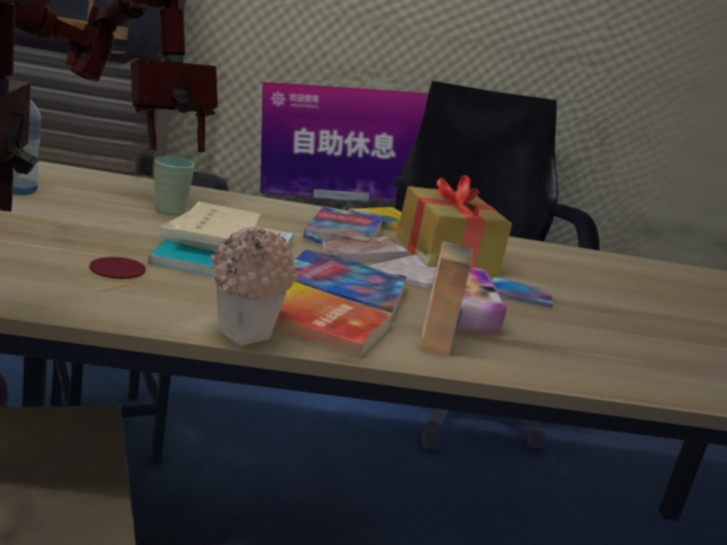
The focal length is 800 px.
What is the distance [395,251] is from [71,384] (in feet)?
2.747

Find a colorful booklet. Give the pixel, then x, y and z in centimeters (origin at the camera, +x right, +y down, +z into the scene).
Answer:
(363, 225), at (0.1, -10.0, 171.3)

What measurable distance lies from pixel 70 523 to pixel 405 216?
0.908 m

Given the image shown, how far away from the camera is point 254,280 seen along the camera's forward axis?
1.096 m

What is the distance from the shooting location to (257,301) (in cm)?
111.8

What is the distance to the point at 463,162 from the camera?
261.4 cm

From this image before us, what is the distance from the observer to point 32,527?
3.688 feet

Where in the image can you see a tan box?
(457, 263)

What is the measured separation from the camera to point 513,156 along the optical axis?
2619 millimetres

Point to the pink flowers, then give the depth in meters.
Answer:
(254,311), 1.124 meters

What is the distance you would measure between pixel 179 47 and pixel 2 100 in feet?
2.175

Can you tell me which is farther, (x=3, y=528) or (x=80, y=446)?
(x=80, y=446)

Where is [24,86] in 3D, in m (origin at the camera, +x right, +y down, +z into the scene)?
(-0.435, -0.238, 1.025)

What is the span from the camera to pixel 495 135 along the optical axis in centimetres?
263.6

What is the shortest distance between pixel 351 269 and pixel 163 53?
0.584 m

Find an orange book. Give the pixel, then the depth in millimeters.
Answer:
(346, 320), 1233 millimeters

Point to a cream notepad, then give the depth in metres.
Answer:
(225,220), 1.473 metres

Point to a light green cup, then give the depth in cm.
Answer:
(167,170), 157.6 cm

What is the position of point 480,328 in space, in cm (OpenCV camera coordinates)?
(19.6, 9.4, 133.9)

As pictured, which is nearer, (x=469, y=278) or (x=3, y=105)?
(x=3, y=105)

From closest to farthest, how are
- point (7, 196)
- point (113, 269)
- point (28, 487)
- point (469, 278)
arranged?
point (7, 196) < point (28, 487) < point (113, 269) < point (469, 278)

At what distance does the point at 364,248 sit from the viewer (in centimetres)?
159.0

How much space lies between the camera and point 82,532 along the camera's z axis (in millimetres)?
1133
